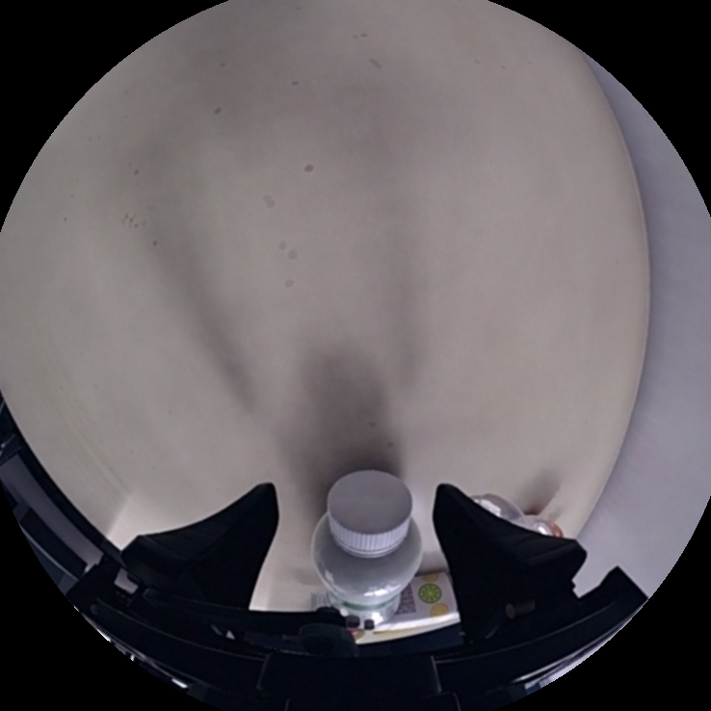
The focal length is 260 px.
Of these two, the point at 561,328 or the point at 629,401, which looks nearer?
the point at 561,328

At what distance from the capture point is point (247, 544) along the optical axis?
0.068 m

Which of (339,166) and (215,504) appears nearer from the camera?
(339,166)

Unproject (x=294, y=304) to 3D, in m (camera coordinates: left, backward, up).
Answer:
(0.025, -0.104, 0.021)

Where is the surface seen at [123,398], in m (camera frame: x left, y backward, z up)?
(0.139, -0.112, -0.026)

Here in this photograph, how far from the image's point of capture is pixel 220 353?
4.28 inches

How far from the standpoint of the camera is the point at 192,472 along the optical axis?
5.26 inches

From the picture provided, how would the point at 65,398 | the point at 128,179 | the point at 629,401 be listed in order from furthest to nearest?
the point at 629,401, the point at 65,398, the point at 128,179

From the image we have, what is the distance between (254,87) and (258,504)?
17.6 centimetres

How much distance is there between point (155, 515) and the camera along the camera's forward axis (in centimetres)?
15.3

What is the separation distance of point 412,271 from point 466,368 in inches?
2.18

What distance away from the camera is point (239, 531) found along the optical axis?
0.210 ft

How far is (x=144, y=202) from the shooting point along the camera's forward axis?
0.079 metres

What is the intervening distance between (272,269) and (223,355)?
0.149 feet

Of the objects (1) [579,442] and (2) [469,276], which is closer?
(2) [469,276]

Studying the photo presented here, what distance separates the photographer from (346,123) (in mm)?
78

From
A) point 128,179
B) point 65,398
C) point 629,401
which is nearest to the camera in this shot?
point 128,179

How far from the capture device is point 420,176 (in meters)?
0.089

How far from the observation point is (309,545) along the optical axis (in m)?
0.169

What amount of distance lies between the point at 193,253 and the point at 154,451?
0.127 m

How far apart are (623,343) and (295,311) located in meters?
0.240

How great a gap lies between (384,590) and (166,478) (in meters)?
0.156

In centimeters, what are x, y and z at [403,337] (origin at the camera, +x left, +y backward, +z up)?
(-2.1, -11.3, 0.8)
